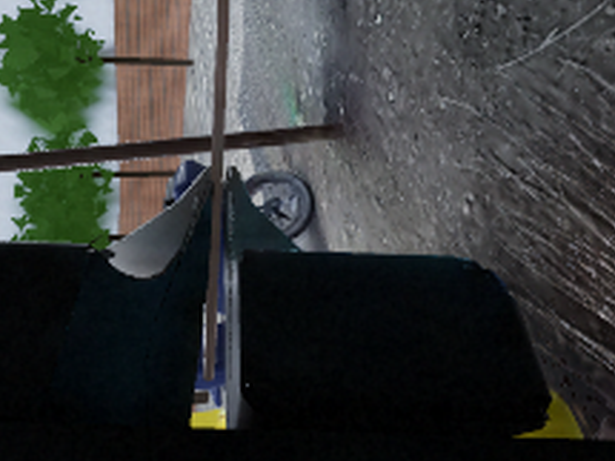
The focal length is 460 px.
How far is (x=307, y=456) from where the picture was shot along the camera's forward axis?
0.030m

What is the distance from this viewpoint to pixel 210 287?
0.140 meters

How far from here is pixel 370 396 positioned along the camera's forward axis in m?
0.032

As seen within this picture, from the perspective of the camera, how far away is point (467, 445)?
32mm

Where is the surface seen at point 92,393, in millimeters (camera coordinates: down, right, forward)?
(12, -18, 39)

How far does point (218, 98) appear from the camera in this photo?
4.60 inches

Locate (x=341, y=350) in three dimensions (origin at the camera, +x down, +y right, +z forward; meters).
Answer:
(0.007, 0.001, 0.033)

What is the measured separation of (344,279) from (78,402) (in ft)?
0.072

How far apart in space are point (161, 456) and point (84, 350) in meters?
0.012

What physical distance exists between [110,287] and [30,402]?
12mm

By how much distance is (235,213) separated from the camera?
0.331 feet

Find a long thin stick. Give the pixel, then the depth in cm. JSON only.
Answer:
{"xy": [218, 187], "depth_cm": 12.8}

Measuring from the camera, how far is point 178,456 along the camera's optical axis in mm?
29

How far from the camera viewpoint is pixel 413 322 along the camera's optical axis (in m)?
0.034

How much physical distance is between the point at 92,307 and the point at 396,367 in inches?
0.89
